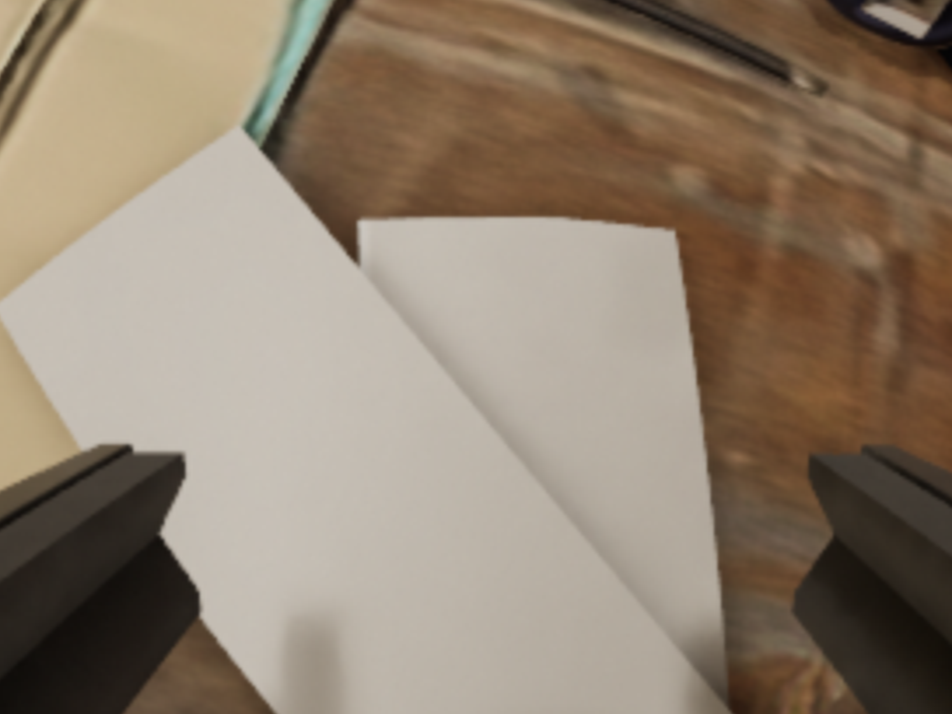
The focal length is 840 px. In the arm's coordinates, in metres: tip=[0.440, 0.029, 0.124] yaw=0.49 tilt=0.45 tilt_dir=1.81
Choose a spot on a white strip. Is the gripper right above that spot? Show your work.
White strip: pixel (631, 439)
Spot straight below the gripper: (456, 553)
Gap right in the image ≈ 0.044 m
Gap up in the image ≈ 0.029 m
Image right, in the arm's axes = (cos(yaw), sin(yaw)) = (cos(0.49), sin(0.49)) = (0.882, 0.471)
Image up, in the arm's axes = (-sin(yaw), cos(yaw)) = (-0.471, 0.882)
Move = gap right × image right + gap up × image up = 0.044 × (0.882, 0.471) + 0.029 × (-0.471, 0.882) = (0.025, 0.046) m
New position = tip + move = (0.440, 0.029) + (0.025, 0.046) = (0.465, 0.075) m
Distance to move = √(0.025² + 0.046²) = 0.052 m
Lined up (within 0.02 m)? 0.052 ≥ 0.02, so no
